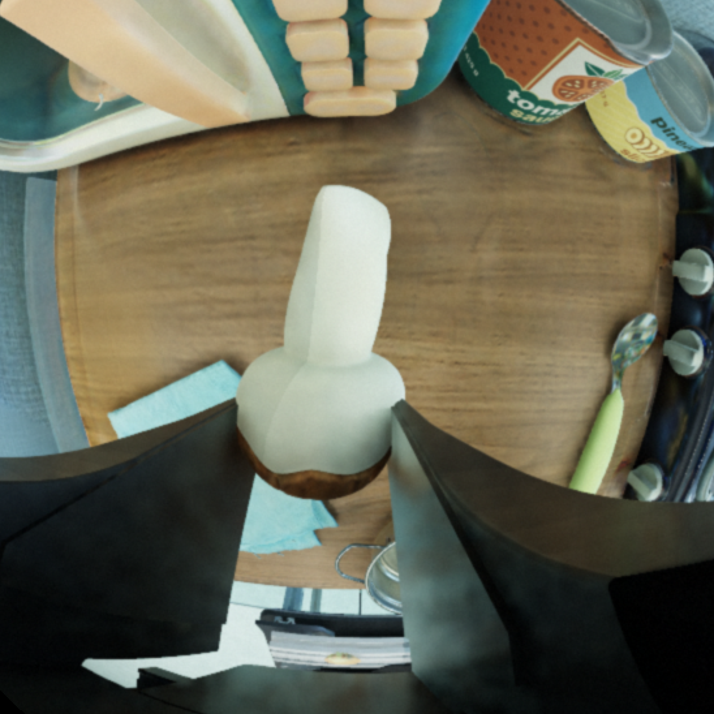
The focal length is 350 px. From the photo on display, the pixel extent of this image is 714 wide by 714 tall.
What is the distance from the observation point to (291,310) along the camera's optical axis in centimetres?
9.3

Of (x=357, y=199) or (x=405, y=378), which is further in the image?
(x=405, y=378)

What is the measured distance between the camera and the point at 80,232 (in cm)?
14.6

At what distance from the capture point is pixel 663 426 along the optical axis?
161 millimetres

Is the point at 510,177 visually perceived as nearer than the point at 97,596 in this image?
No

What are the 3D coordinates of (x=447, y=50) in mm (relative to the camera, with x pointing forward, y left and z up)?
(74, -28, 94)

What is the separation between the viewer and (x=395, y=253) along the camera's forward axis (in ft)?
0.50

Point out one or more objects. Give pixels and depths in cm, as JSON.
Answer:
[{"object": "spoon", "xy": [611, 413], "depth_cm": 16.2}]

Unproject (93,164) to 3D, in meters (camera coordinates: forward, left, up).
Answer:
(0.135, 0.151, 0.107)

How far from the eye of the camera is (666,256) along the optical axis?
0.15 meters

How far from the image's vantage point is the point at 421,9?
2.00 inches

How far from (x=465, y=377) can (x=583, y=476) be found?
0.11 metres

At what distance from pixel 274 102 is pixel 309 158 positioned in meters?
0.03

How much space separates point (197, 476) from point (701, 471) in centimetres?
27.4

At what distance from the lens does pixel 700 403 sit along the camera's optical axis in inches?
5.18

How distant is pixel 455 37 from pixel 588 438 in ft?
0.72

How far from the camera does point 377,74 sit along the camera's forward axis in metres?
0.09
